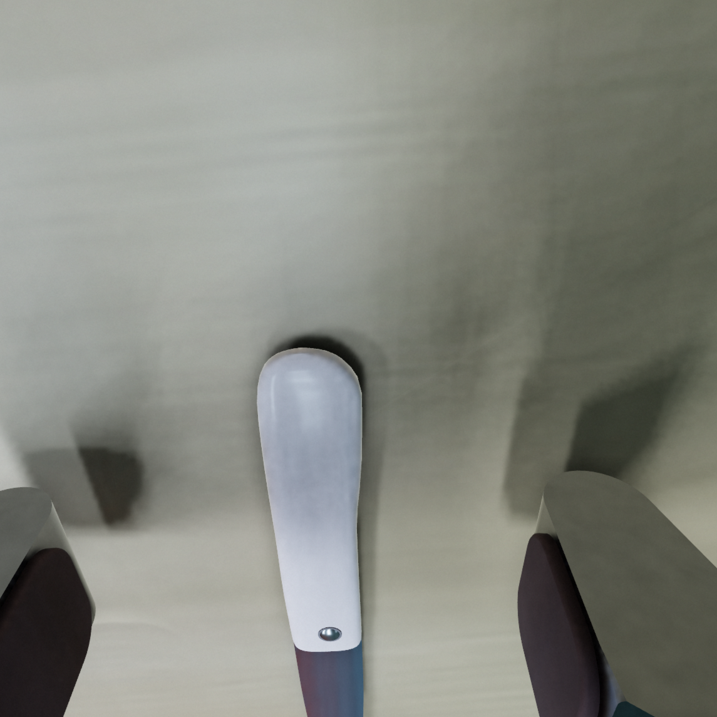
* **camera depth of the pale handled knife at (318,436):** 3.9 inches
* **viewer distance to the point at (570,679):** 3.0 inches
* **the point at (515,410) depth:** 4.4 inches
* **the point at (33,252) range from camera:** 3.6 inches
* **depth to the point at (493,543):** 5.3 inches
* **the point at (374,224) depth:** 3.6 inches
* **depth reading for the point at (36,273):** 3.7 inches
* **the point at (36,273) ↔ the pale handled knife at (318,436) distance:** 2.6 inches
